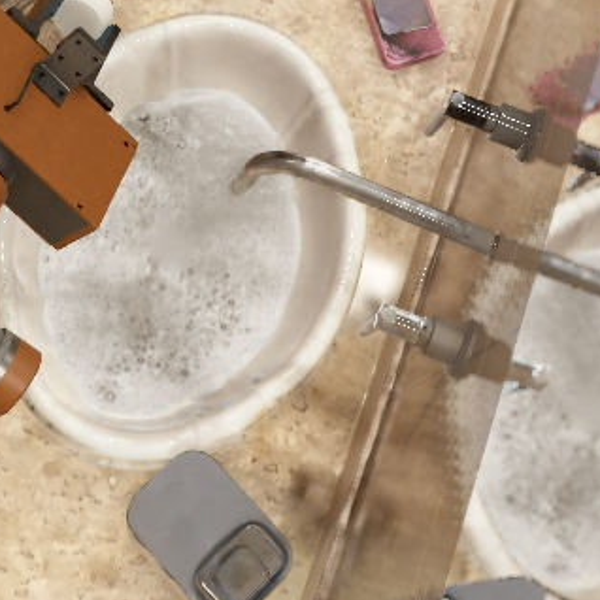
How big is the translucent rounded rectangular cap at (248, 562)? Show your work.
Physical size ≈ 6.8 cm
Edge pixels: (212, 599), (269, 542)
Size in the image = √((269 − 212)² + (599 − 542)²) = 81 px
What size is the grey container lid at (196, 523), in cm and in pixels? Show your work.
Physical size ≈ 14.1 cm
Edge pixels: (153, 475), (265, 599)
Size in the image = √((265 − 153)² + (599 − 475)²) = 167 px
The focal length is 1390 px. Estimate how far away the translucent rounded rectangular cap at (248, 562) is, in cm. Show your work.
Distance from the camera = focal length × physical size ÷ size in the image = 1390 × 6.8 ÷ 81 = 116.7 cm
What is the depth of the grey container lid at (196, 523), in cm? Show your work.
Distance from the camera = focal length × physical size ÷ size in the image = 1390 × 14.1 ÷ 167 = 117.4 cm
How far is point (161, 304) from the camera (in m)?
1.48
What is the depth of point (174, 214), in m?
1.51
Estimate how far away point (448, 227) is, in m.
1.15
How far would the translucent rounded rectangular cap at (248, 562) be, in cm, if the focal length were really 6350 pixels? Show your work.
Distance from the camera = focal length × physical size ÷ size in the image = 6350 × 6.8 ÷ 81 = 533.1 cm
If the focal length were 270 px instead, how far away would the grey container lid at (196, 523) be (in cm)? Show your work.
Distance from the camera = focal length × physical size ÷ size in the image = 270 × 14.1 ÷ 167 = 22.8 cm
